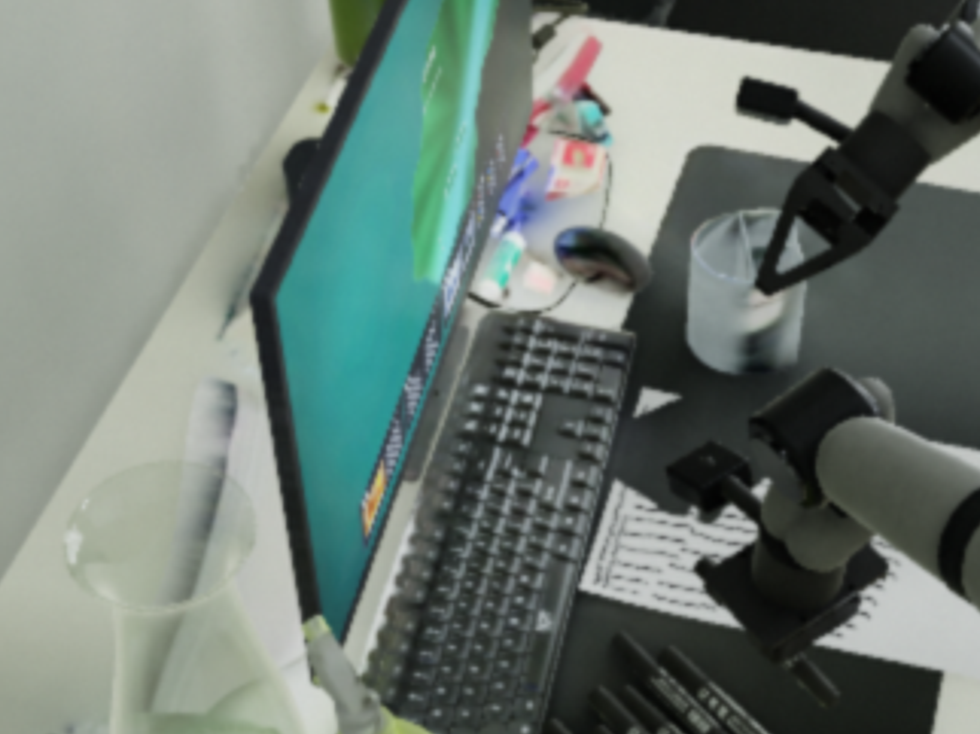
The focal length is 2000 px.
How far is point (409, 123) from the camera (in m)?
1.29
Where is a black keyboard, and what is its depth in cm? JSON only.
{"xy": [512, 394], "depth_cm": 157.3}
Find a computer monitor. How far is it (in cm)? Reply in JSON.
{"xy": [351, 236], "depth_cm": 119.5}
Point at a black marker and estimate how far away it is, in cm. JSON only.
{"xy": [716, 695], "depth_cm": 137.1}
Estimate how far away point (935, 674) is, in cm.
139.7
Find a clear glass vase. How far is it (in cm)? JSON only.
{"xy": [171, 683], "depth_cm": 117.4}
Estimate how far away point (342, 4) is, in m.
1.85
